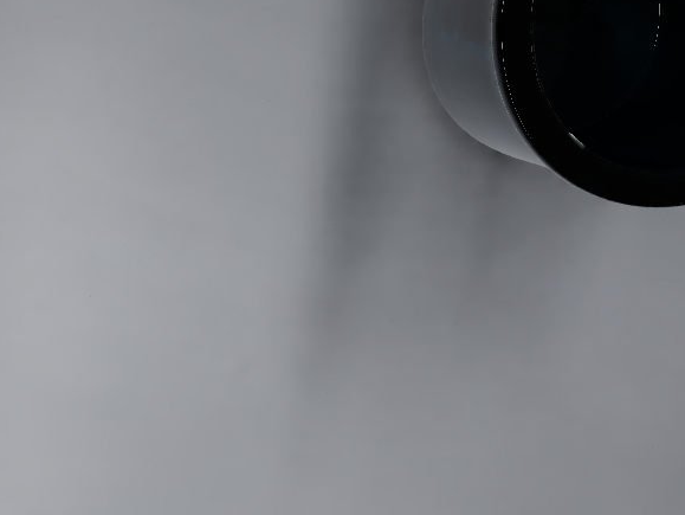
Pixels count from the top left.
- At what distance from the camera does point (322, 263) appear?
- It's about 296 millimeters away.
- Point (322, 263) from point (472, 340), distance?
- That's roughly 72 millimeters.
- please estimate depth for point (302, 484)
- Approximately 318 millimeters.
